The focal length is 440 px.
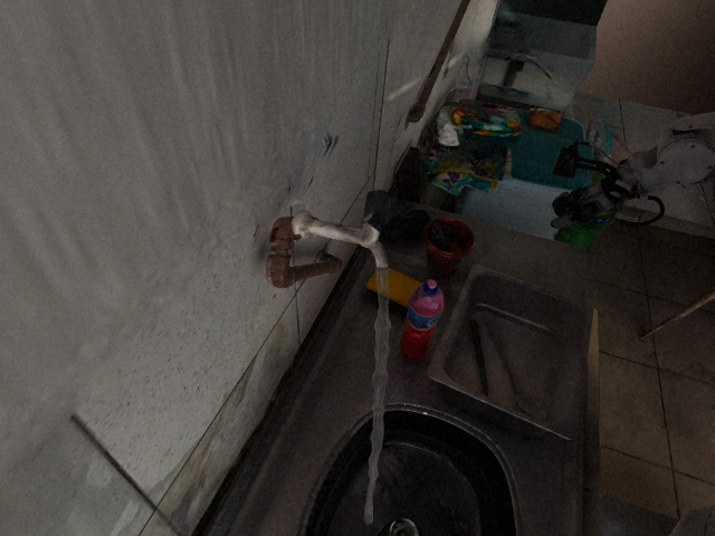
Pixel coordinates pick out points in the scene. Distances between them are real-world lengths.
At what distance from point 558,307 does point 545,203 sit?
24.26 inches

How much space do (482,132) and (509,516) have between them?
3.864ft

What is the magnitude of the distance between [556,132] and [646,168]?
0.929 meters

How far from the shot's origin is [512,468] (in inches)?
31.10

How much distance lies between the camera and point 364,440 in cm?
88.4

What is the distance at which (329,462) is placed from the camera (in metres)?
0.782

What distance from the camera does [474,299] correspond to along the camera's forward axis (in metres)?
1.027

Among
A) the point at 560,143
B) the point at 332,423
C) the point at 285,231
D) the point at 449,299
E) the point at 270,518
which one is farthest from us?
the point at 560,143

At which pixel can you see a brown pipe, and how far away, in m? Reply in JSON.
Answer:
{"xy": [279, 274], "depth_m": 0.523}

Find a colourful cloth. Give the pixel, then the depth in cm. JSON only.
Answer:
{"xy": [509, 131], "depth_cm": 153.2}

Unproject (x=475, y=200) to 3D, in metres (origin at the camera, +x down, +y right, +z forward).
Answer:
(-0.235, 0.409, 1.533)

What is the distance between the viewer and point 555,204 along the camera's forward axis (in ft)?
3.072

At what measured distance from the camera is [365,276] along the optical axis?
1.074 m

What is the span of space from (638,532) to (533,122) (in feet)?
4.483

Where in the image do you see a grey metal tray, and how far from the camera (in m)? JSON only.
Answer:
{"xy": [536, 314], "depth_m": 0.993}

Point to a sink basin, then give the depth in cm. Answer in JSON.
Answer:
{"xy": [454, 427], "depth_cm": 85.1}

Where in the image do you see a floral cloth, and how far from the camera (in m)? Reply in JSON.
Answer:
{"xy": [470, 166], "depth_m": 1.401}

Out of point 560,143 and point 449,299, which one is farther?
point 560,143

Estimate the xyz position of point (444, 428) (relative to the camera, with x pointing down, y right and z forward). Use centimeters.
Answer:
(31.5, 17.0, 86.6)

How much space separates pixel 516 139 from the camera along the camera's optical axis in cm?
152.0

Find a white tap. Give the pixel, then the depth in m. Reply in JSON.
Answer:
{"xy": [370, 231], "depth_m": 0.485}

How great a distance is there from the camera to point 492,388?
2.937ft
